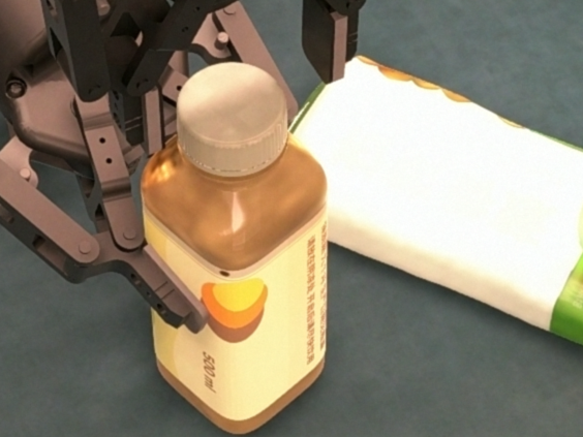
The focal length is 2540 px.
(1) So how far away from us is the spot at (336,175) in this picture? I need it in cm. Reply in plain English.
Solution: Maybe 111.5 centimetres.
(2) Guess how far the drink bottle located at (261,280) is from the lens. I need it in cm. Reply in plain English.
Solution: It's 98.1 centimetres away.
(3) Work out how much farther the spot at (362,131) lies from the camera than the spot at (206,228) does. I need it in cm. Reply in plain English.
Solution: That's about 17.1 centimetres.
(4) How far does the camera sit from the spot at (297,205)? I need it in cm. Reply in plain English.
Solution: Around 96.6 centimetres.
